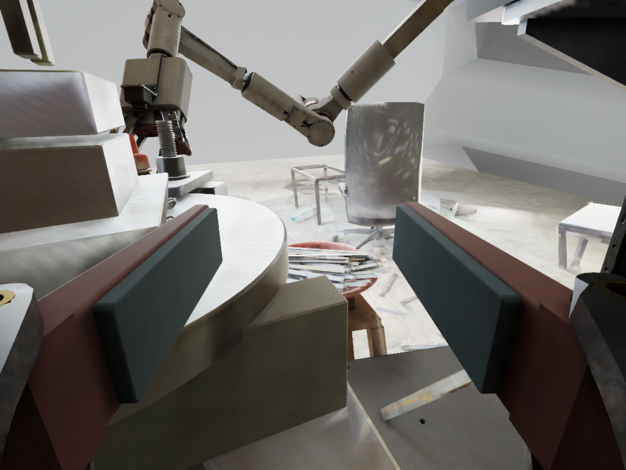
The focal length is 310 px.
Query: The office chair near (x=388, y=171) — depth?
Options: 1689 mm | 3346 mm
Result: 1689 mm
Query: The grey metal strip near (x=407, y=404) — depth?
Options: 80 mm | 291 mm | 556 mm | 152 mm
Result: 556 mm
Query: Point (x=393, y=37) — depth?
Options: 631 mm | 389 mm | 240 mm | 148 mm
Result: 631 mm
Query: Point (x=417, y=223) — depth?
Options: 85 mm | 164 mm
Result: 85 mm
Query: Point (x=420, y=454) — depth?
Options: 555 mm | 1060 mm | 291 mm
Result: 555 mm
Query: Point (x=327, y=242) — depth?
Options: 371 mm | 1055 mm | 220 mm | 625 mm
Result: 1055 mm
